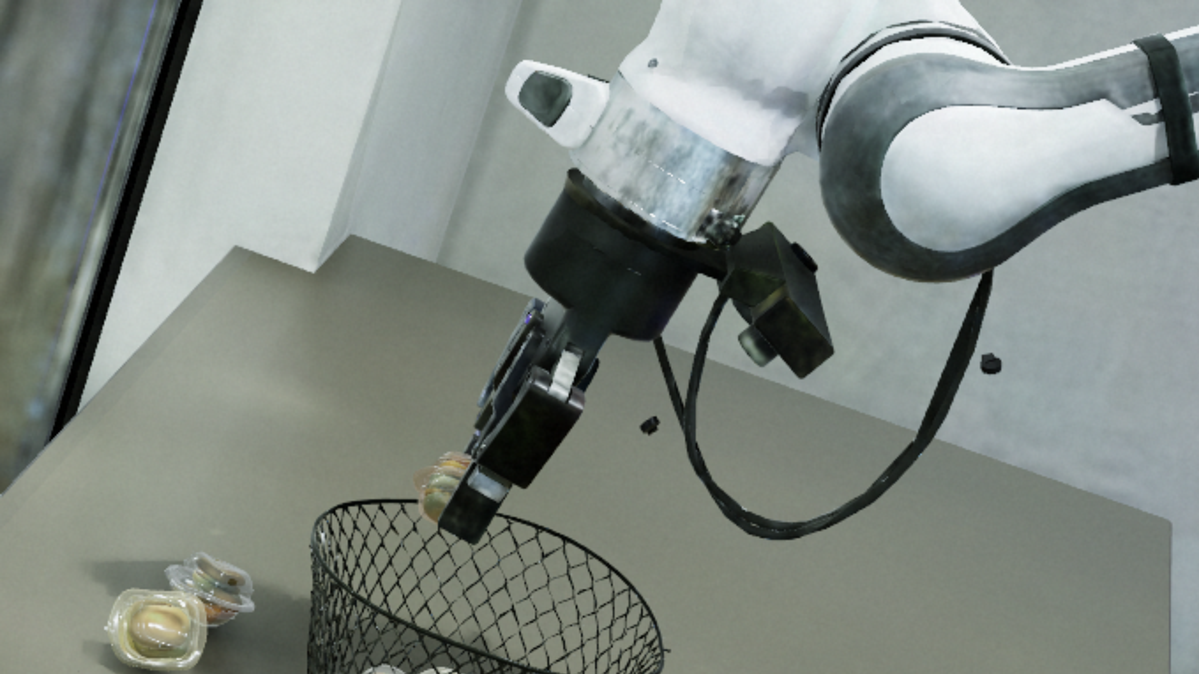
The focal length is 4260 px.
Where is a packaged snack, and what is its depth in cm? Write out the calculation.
Pixel: (168, 630)
Edge pixels: (104, 629), (206, 629)
Span in pixels = 206 - 104 = 102 px
Physical span: about 5.1 cm
Distance from the camera = focal length * physical span / span in pixels = 4260 * 5.1 / 102 = 213.0 cm
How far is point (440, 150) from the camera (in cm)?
322.7
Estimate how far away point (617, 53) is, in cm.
342.0
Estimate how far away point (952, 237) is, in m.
1.863
